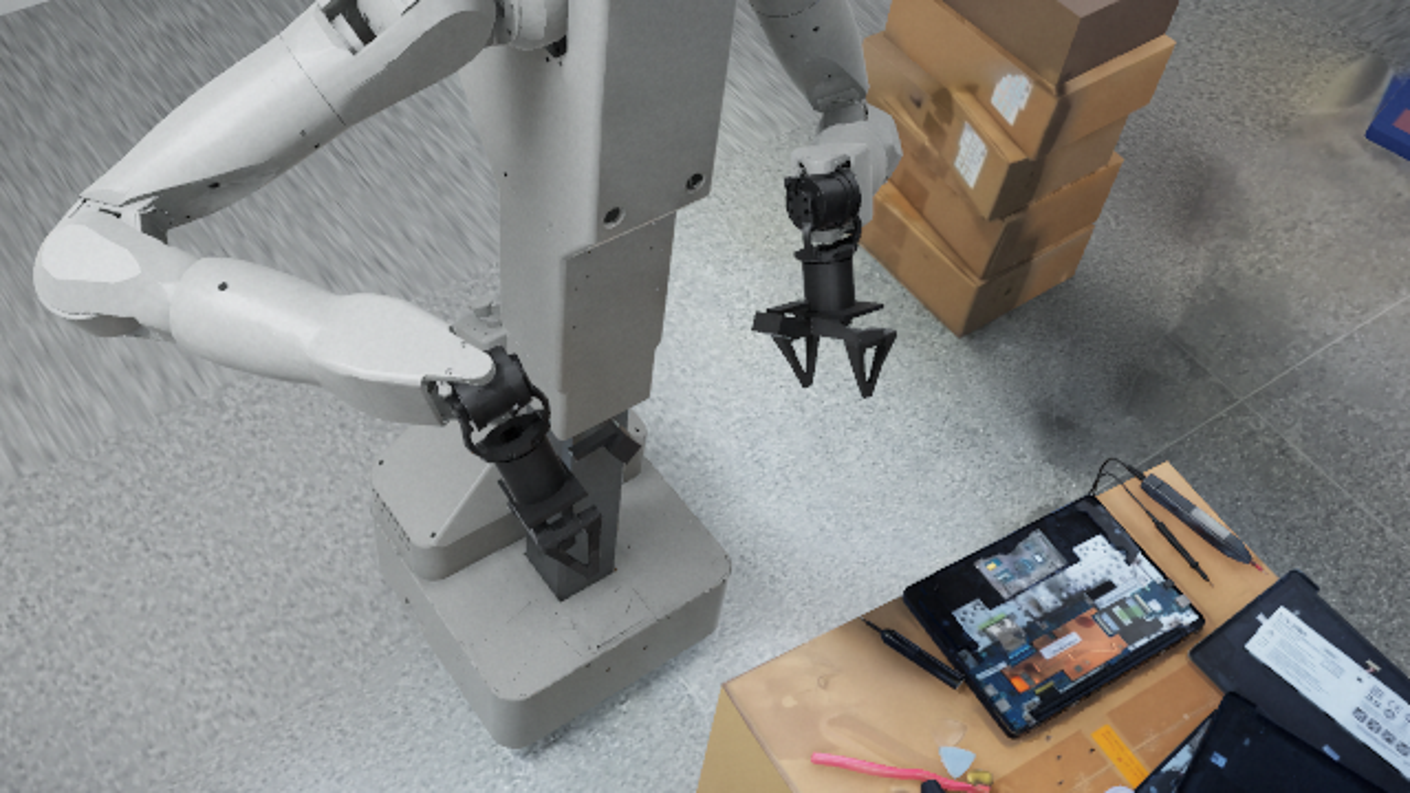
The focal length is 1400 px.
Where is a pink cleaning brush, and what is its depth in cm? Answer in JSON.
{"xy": [974, 780], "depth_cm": 144.2}
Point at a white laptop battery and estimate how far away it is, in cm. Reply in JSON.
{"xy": [1342, 692], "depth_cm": 155.9}
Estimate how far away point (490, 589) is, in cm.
245.5
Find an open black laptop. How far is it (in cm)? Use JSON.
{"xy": [1012, 622], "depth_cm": 156.1}
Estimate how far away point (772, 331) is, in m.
1.504
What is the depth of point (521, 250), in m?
1.838
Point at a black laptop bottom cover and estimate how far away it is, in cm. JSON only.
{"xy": [1329, 739], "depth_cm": 152.6}
